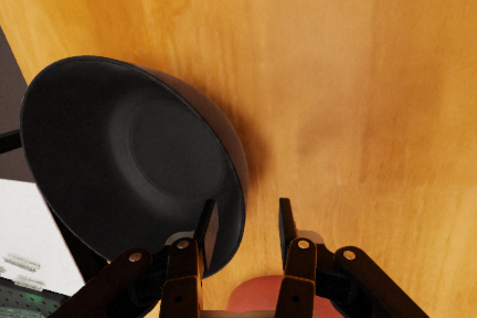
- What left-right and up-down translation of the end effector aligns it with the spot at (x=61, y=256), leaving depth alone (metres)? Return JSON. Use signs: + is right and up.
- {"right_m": -0.259, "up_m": -0.162}
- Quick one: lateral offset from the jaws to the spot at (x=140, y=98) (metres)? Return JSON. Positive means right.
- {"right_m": -0.088}
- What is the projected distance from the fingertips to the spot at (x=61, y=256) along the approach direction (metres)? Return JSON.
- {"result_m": 0.123}
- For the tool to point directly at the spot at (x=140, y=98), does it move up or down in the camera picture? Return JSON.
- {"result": "up"}
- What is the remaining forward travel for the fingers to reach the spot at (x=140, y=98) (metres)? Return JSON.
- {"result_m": 0.073}
